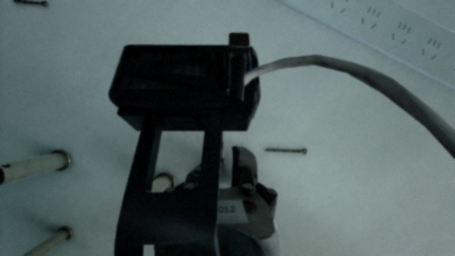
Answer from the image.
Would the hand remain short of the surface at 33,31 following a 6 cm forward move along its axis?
No.
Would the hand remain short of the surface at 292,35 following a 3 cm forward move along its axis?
Yes.
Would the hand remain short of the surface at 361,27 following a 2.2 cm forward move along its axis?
Yes.
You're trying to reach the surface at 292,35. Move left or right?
Right.
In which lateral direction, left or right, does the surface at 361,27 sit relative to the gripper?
Right.
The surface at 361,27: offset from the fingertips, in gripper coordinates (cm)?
Right 17.0 cm, up 15.8 cm and forward 4.5 cm.
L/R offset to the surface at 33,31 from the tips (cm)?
Left 23.1 cm.
